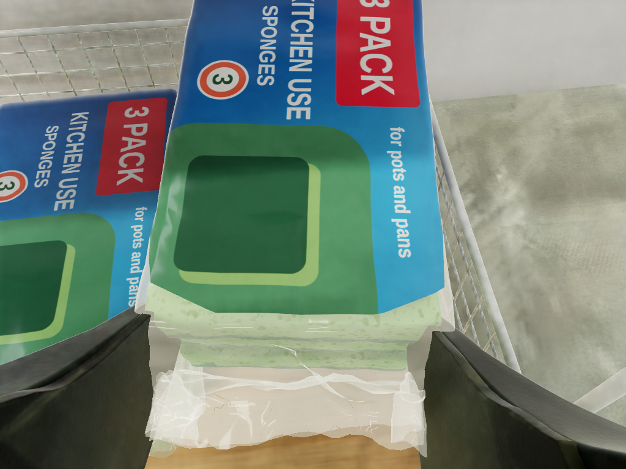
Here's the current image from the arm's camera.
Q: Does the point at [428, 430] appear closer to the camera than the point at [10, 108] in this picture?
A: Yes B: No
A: A
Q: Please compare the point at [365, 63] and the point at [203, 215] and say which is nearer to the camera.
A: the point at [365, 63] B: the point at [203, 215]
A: B
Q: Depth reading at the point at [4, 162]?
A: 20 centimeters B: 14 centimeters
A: A
